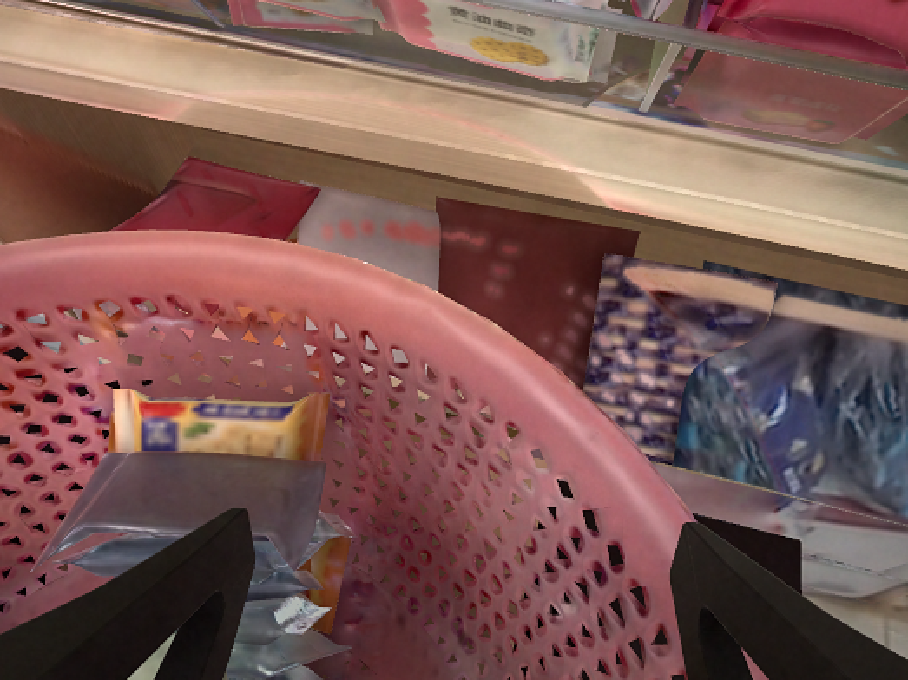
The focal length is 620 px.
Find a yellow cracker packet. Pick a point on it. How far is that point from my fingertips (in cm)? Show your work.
Where the fingertips would meet: pixel (461, 542), depth ~ 11.6 cm
Yellow cracker packet: pixel (268, 425), depth ~ 24.6 cm
Ahead = object depth - fingertip depth = 24.6 - 11.6 = 13.0 cm
Right of the fingertips ~ -7.9 cm
Down from the fingertips ~ -1.1 cm
Distance = sqrt(ahead**2 + right**2 + down**2) = sqrt(13.0**2 + (-7.9)**2 + (-1.1)**2) = 15.3 cm
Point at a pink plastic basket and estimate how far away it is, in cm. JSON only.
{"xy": [467, 342], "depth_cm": 20.9}
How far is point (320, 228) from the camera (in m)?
0.450
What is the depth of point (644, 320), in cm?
40.8
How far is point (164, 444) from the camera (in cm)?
24.3
